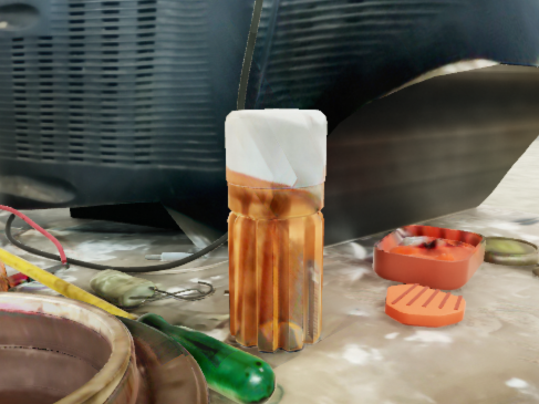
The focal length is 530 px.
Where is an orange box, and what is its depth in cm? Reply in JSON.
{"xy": [390, 261], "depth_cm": 39.9}
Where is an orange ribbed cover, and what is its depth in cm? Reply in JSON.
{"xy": [431, 302], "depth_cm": 34.0}
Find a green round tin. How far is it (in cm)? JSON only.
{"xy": [500, 249], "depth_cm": 45.3}
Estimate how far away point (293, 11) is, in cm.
37.4
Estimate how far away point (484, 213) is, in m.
0.621
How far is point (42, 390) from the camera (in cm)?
24.6
